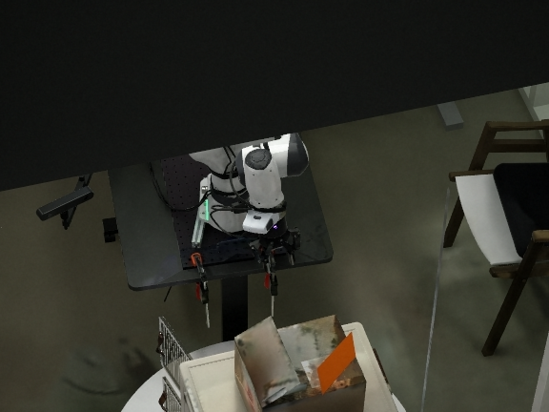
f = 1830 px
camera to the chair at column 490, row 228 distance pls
~625 cm.
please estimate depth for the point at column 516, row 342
~644 cm.
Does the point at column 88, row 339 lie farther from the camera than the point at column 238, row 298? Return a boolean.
True
